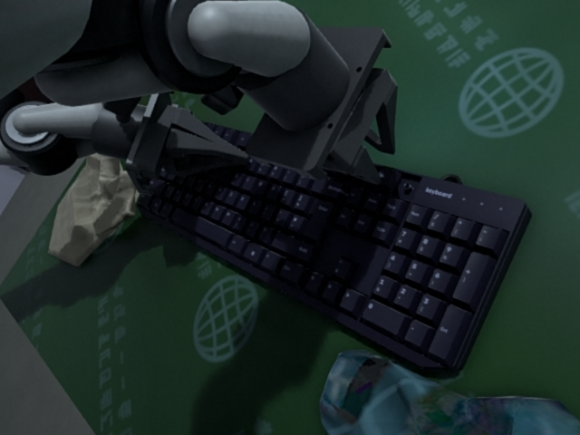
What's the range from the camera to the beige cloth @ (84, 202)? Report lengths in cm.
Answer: 68.9 cm
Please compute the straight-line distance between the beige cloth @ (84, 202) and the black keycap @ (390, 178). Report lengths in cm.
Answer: 46.8 cm
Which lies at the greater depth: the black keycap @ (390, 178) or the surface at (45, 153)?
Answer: the surface at (45, 153)
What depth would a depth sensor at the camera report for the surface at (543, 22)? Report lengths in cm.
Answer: 39.5 cm
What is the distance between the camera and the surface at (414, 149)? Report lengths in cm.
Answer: 42.0 cm
